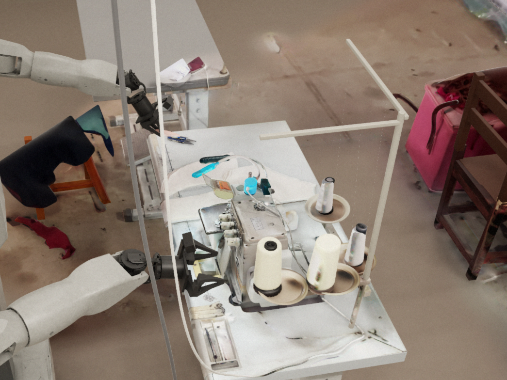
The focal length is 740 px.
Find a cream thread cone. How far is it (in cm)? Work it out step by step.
Position in the image: (325, 250)
Edges: (310, 262), (337, 266)
Apparent size = √((337 − 310)² + (266 − 262)²) = 27 px
Real size ≈ 6.5 cm
Depth = focal length × real size ÷ apparent size = 740 × 6.5 ÷ 27 = 178.1 cm
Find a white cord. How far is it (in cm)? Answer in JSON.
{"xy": [310, 358], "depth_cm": 190.5}
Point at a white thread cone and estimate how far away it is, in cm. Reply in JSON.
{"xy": [358, 237], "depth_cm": 189.0}
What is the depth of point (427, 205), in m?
3.598
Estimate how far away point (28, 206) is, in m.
3.229
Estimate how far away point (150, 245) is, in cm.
335.7
